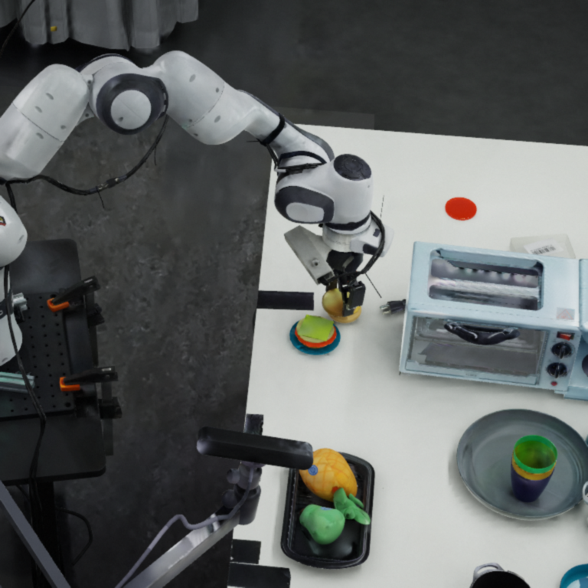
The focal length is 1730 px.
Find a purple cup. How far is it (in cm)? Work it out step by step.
Pixel: (520, 483)
Edges: (510, 477), (545, 487)
Size in the image = √((545 - 510)² + (487 - 477)²) = 36 px
True size ≈ 6.3 cm
Depth = focal length × true size / size in the image = 1730 × 6.3 / 36 = 302.8 cm
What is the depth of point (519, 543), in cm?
303.9
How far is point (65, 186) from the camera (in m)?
3.157
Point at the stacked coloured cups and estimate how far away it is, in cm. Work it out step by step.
Pixel: (537, 450)
Edges: (513, 454), (557, 454)
Size in the image = 557 - 513 = 44 px
True size ≈ 7.6 cm
Depth = focal length × true size / size in the image = 1730 × 7.6 / 44 = 298.8 cm
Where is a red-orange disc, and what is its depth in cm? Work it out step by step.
Pixel: (465, 210)
Edges: (445, 205), (476, 212)
Size in the image = √((476 - 445)² + (212 - 205)²) = 32 px
True size ≈ 6.6 cm
Depth = focal length × true size / size in the image = 1730 × 6.6 / 32 = 356.8 cm
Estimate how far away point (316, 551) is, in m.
3.000
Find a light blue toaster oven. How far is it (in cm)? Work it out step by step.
Pixel: (540, 363)
Edges: (493, 382), (507, 251)
Size in the image = √((507 - 493)² + (382 - 251)²) = 132 px
True size ≈ 24.9 cm
Depth = focal length × true size / size in the image = 1730 × 24.9 / 132 = 326.3 cm
